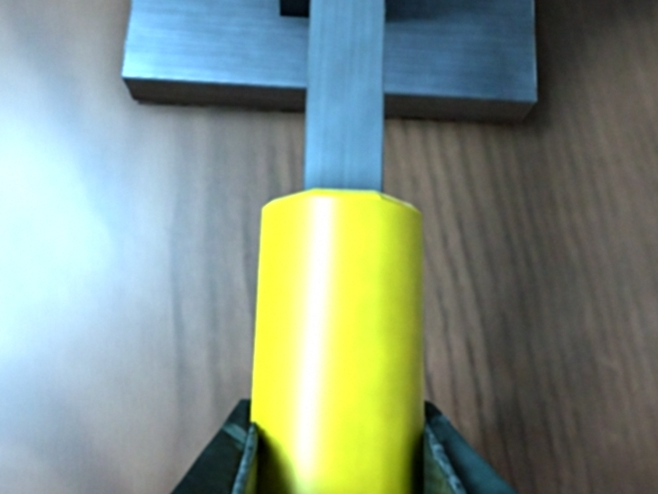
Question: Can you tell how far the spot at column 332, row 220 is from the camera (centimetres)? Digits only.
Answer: 8.5

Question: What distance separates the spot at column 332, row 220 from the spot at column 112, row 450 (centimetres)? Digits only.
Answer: 11.0

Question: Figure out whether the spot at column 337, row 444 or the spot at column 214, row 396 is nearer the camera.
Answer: spot at column 337, row 444

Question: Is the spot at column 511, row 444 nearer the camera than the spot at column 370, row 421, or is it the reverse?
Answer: spot at column 370, row 421

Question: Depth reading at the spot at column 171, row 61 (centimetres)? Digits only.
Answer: 17.4

